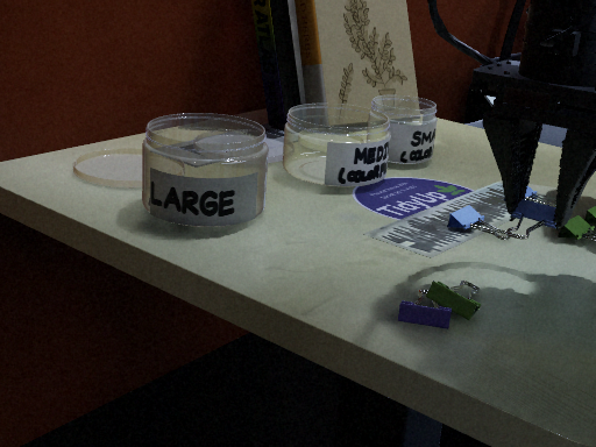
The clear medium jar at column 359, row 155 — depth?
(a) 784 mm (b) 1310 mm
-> a
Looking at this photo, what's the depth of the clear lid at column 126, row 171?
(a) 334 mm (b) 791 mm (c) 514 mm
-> b
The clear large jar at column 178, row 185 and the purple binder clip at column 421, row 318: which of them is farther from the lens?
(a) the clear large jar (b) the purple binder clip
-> a
